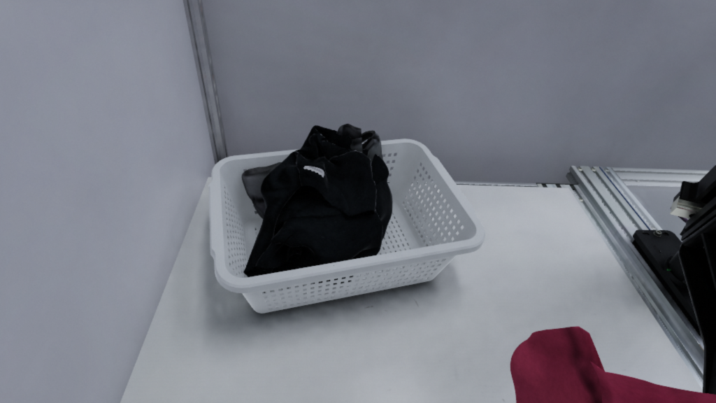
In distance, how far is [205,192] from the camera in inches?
29.44

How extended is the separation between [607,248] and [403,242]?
13.86 inches

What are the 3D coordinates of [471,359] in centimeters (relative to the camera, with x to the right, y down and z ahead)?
(14.7, 20.4, 53.5)

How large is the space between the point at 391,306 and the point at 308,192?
205 mm

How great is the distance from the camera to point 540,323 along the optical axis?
1.913ft

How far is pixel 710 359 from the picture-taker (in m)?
0.194

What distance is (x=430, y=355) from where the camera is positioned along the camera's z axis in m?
0.535

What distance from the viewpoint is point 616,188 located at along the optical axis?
32.95 inches

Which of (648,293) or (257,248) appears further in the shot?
(648,293)

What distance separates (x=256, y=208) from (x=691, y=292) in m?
0.580

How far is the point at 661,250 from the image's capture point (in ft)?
2.237

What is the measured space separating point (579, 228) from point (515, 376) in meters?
0.609

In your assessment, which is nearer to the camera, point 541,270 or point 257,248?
point 257,248

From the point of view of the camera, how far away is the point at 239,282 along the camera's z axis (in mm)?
466

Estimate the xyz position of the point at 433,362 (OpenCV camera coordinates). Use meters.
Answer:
(0.097, 0.205, 0.528)

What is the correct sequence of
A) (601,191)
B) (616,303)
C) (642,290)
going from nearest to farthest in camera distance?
1. (616,303)
2. (642,290)
3. (601,191)

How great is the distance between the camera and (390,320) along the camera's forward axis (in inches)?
22.45
